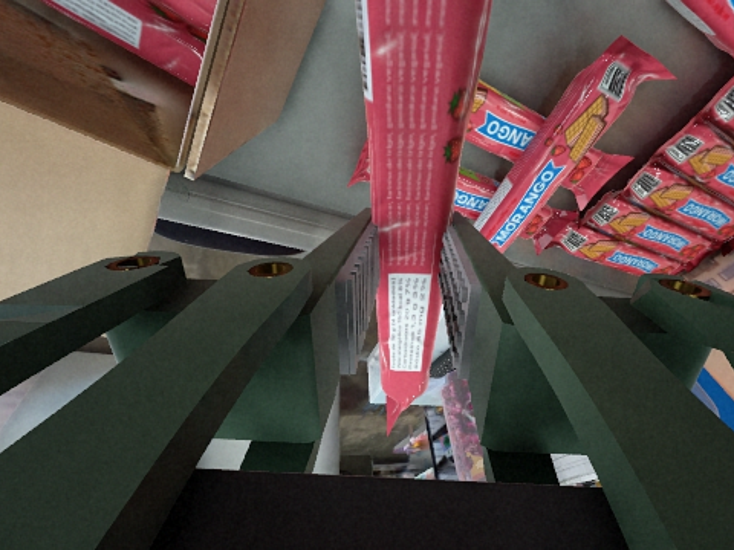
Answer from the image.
Estimate the distance that separates the surface at (687,16) and the pink packet @ (428,38). Reply in plain English.
Answer:
Straight-line distance, the surface at (687,16) to the pink packet @ (428,38): 11.6 in.
So which is further, the surface at (19,245) or the pink packet @ (428,38)? Use a full sentence.
Answer:
Seen from the camera, of the surface at (19,245) and the pink packet @ (428,38) the further one is the surface at (19,245).
I want to know how far the surface at (265,141) is from the camera. Use a full sentence.
Answer:
The surface at (265,141) sits 10.8 in from the camera.
Give me the range from the camera to the surface at (499,115). Use a full sentence.
Answer:
The distance between the lens and the surface at (499,115) is 9.1 in.
What is the Euclidean distance between the surface at (447,173) and the surface at (335,66)? Use a full sentence.
Answer:
The distance separating the surface at (447,173) and the surface at (335,66) is roughly 8.1 in.
I'd like the distance from the camera to the surface at (687,16). Use a full sentence.
Answer:
Seen from the camera, the surface at (687,16) lies at a depth of 7.6 in.
What's the depth of the surface at (335,66) in this frame? Use a full sentence.
Answer:
The z-distance from the camera to the surface at (335,66) is 9.2 in.
